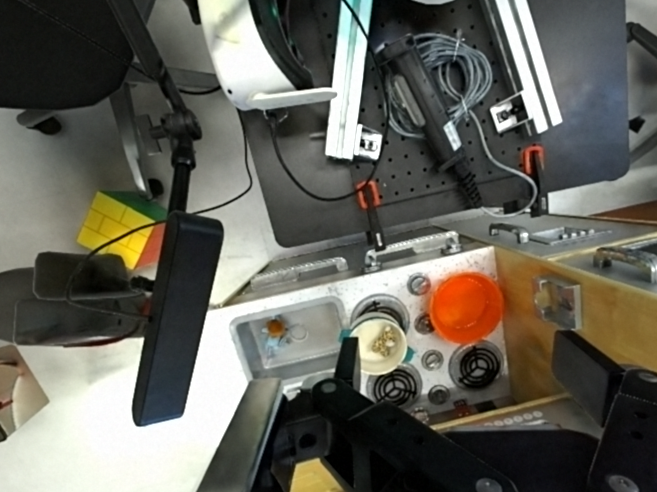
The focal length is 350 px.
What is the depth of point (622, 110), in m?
0.549
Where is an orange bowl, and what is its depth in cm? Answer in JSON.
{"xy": [465, 314], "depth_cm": 77.3}
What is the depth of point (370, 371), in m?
0.731
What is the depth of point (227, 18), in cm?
33.6
